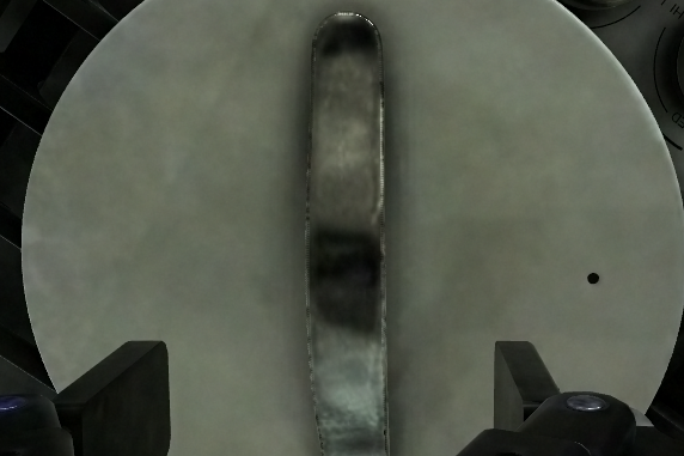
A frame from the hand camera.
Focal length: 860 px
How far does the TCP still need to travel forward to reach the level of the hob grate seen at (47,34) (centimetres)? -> About 13.1cm.
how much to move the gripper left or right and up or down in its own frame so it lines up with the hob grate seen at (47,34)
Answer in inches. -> Go 4.1in left and 3.0in up.
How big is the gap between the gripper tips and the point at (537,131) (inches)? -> About 4.6in from the point at (537,131).
